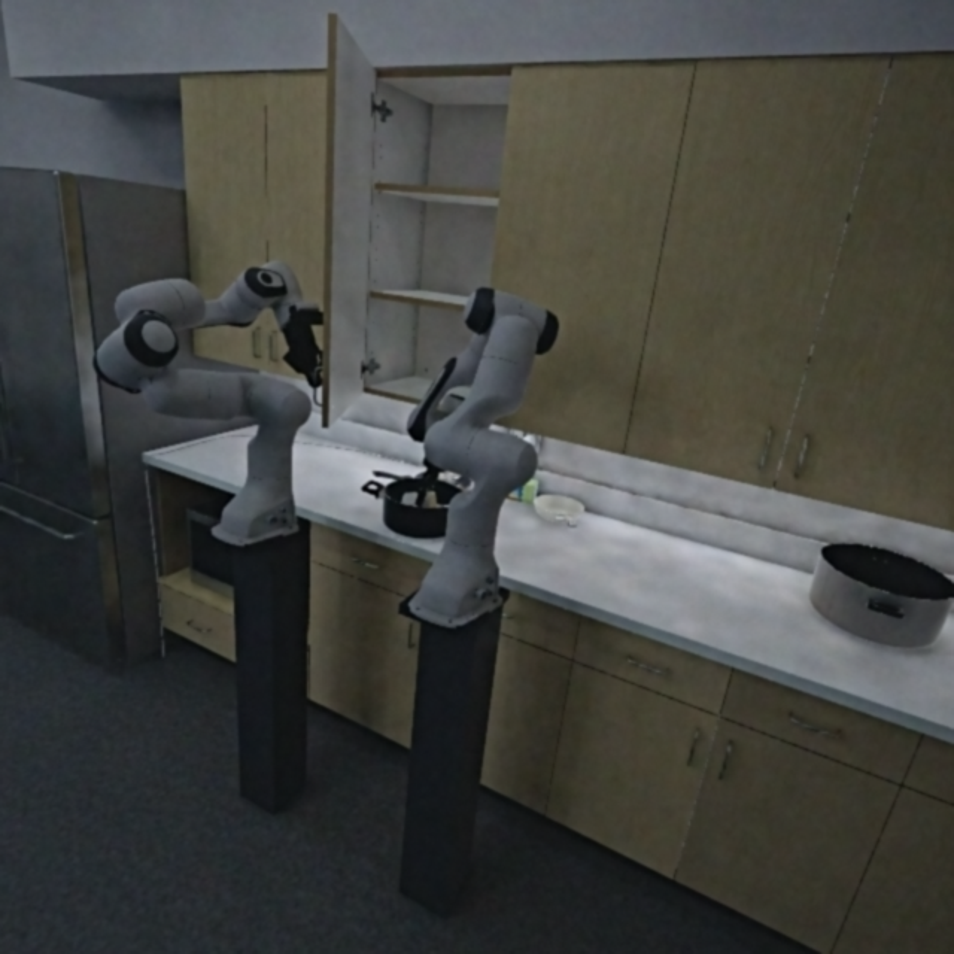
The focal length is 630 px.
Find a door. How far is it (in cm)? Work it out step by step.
Pixel: (643, 757)
Edges: (557, 751), (697, 790)
Apparent span = √((697 − 557)² + (790 − 751)²) = 145 px
Physical span ≈ 37.5 cm
Distance from the camera = focal length × physical span / apparent span = 630 × 37.5 / 145 = 162.9 cm
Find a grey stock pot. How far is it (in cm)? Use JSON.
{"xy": [863, 599], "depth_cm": 153.1}
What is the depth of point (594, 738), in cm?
172.1
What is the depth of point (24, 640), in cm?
257.3
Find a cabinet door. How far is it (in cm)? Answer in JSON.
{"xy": [607, 119], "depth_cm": 151.5}
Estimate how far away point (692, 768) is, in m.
1.605
